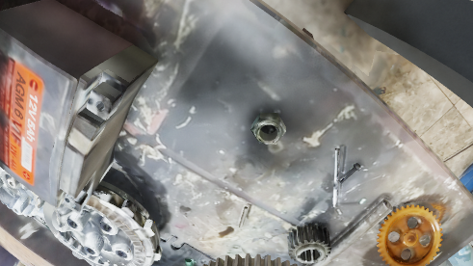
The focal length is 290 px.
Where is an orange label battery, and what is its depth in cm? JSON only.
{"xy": [92, 87], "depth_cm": 12.2}
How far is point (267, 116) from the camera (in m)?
0.184
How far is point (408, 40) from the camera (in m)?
0.505
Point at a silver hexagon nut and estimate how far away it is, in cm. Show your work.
Position in the image: (255, 127)
Edges: (251, 127), (285, 129)
Span in pixels = √((285 - 251)² + (129 - 127)²) = 34 px
Real span ≈ 2.2 cm
Depth = focal length × real span / span in pixels = 290 × 2.2 / 34 = 18.8 cm
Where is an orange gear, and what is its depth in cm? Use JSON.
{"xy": [396, 218], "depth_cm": 22.6}
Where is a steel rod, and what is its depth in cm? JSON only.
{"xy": [347, 238], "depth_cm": 23.9}
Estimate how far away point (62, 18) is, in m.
0.135
